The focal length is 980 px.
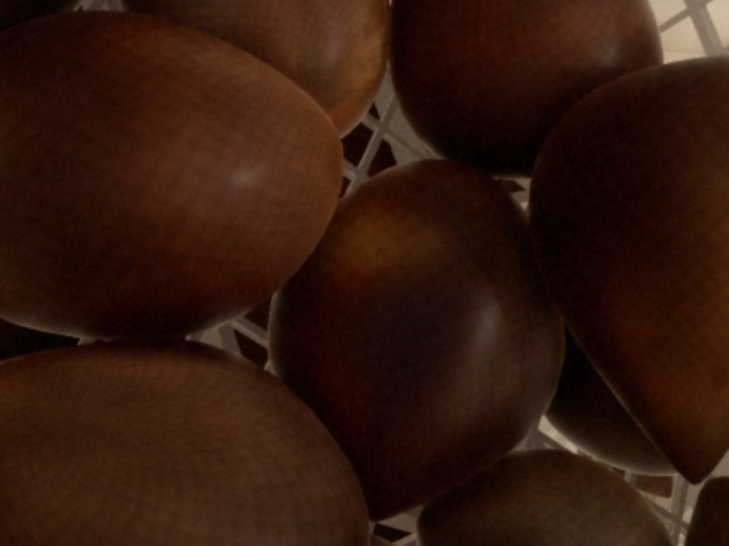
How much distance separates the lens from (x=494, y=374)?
155mm

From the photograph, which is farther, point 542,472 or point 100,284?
point 542,472

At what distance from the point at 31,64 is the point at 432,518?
9.5cm

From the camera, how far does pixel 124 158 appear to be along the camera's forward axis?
4.79 inches

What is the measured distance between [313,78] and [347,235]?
0.03 metres

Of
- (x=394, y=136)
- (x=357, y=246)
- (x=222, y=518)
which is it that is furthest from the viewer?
(x=394, y=136)

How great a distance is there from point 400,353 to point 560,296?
0.087ft

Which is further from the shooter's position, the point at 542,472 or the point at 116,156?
the point at 542,472

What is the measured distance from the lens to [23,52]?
131 mm

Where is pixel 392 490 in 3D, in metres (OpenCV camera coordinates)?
(0.004, 0.034, 0.153)

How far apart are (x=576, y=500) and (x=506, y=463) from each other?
0.055 ft

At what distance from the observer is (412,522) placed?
0.607 ft

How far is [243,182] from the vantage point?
12.5 centimetres

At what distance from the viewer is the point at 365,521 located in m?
0.13

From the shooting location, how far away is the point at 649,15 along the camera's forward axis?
172mm

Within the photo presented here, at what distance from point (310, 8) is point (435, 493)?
0.08 meters

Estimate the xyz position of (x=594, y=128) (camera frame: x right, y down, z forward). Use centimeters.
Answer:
(3.4, -2.1, 14.4)

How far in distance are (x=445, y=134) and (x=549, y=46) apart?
0.02 metres

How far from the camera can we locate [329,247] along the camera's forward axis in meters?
0.16

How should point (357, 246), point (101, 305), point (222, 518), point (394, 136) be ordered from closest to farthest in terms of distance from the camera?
point (222, 518)
point (101, 305)
point (357, 246)
point (394, 136)

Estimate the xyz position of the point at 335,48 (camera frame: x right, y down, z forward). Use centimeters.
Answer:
(-0.5, -3.8, 16.8)

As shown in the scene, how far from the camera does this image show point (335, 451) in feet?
0.45

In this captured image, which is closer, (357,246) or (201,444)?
(201,444)
